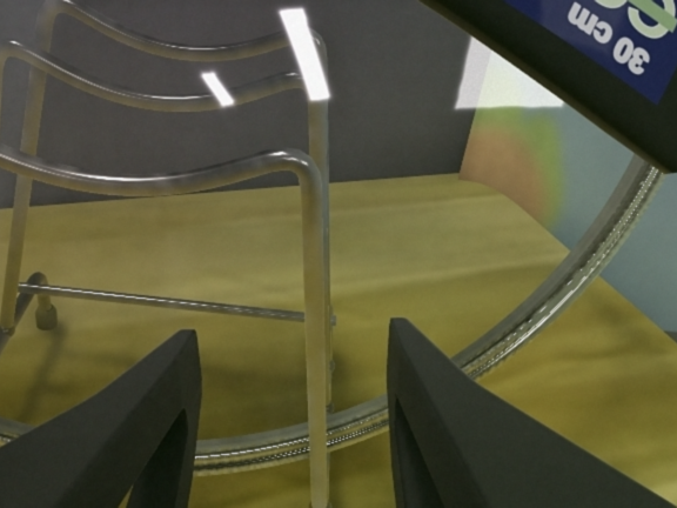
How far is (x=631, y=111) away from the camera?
0.135 m

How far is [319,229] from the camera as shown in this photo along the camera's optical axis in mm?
148

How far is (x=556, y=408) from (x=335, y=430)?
134 mm

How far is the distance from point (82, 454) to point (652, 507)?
0.187 feet

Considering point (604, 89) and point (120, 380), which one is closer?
point (120, 380)

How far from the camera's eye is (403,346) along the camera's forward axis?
109 mm

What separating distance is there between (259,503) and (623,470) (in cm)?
13.5

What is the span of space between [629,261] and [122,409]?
0.322 meters

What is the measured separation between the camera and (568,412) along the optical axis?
0.954 feet

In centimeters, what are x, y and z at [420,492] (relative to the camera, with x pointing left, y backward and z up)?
(-1.2, -11.1, -3.6)

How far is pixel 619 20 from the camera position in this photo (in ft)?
0.429

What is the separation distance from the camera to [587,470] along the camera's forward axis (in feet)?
0.228

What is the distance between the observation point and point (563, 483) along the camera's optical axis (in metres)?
0.067

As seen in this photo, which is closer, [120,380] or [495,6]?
[120,380]

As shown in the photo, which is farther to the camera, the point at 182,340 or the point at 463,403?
the point at 182,340

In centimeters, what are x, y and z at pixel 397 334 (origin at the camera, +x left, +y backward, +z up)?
(-0.9, -11.5, -1.3)

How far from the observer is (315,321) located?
0.528 ft

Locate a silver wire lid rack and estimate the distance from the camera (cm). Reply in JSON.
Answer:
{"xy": [215, 176], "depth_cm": 14.0}
